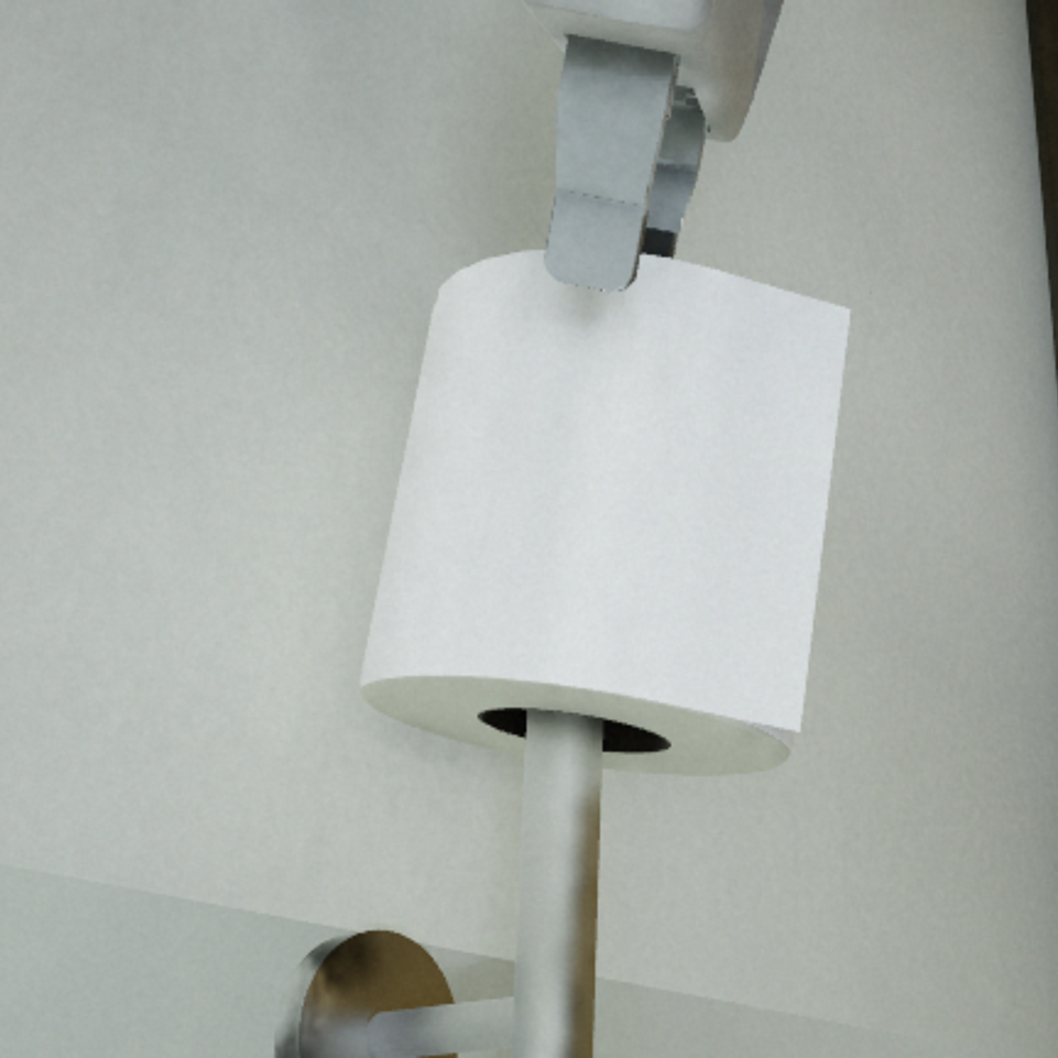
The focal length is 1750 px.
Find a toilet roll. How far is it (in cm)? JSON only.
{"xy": [682, 532], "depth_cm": 38.6}
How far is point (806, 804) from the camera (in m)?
0.594
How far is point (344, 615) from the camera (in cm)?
45.4
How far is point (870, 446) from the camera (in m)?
0.686
